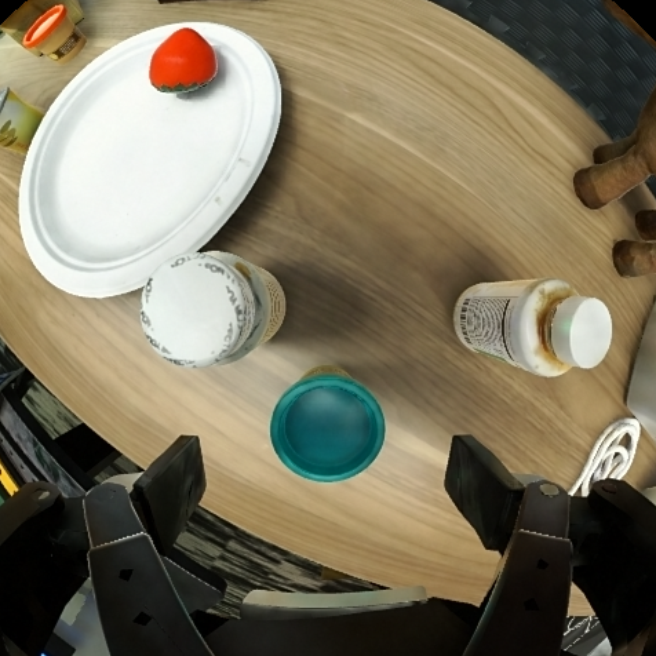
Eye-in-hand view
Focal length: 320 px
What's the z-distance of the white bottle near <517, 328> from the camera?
11.0 cm
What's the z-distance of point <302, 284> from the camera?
17.9 cm
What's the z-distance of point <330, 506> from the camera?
19.2 cm
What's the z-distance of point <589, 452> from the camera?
19.4 cm
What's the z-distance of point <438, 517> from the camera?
19.4 cm
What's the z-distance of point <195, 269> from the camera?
9.4 cm
